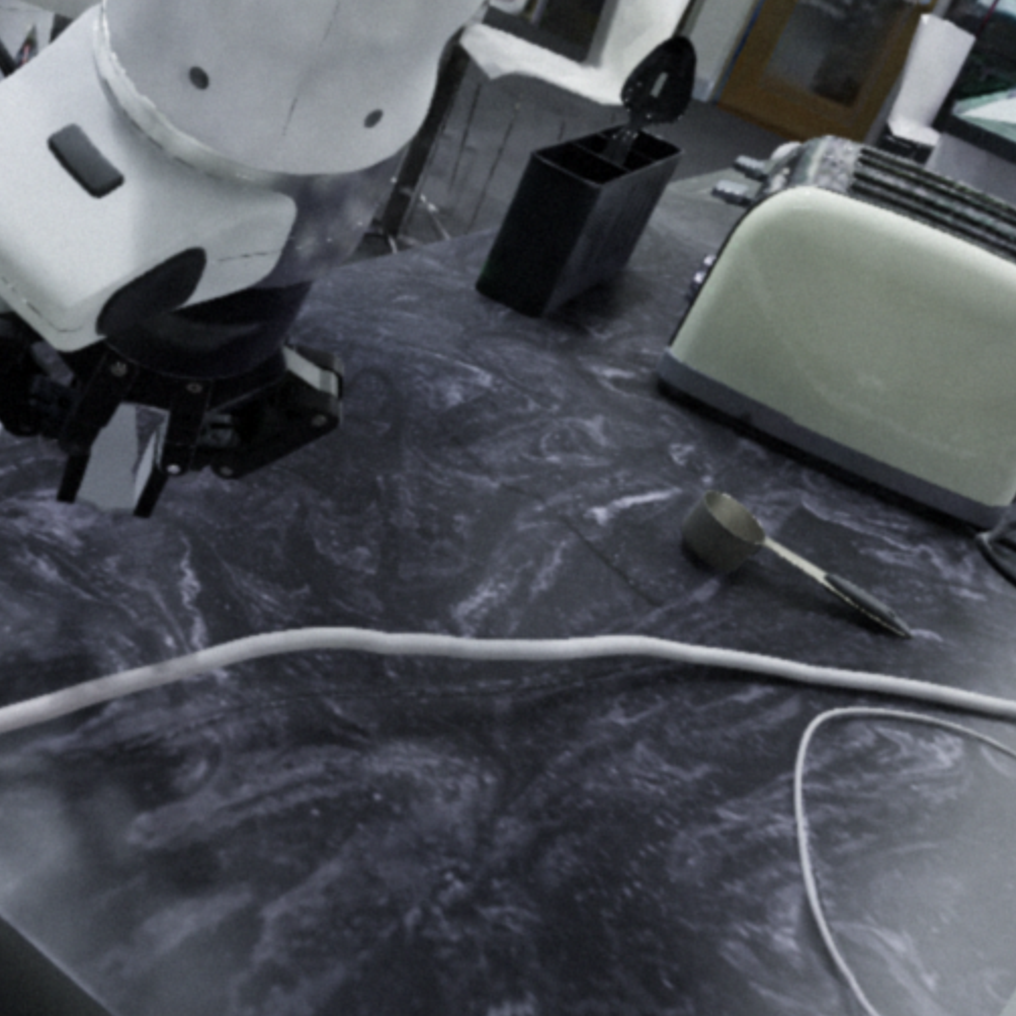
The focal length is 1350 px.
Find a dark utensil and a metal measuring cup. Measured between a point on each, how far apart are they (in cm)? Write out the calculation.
Dark utensil: at (672, 81), depth: about 113.0 cm
Metal measuring cup: at (727, 519), depth: about 78.6 cm
Difference across the image: about 36.0 cm
Depth difference = 113.0 - 78.6 = 34.4 cm
Total distance = sqrt(difference across the image^2 + depth difference^2) = sqrt(36.0^2 + 34.4^2) = 49.8 cm
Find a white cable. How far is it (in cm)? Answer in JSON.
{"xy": [15, 719], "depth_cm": 45.6}
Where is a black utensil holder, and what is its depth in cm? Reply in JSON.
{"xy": [559, 239], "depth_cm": 99.0}
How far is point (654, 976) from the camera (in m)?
0.48
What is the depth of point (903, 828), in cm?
60.7
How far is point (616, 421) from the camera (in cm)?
90.4
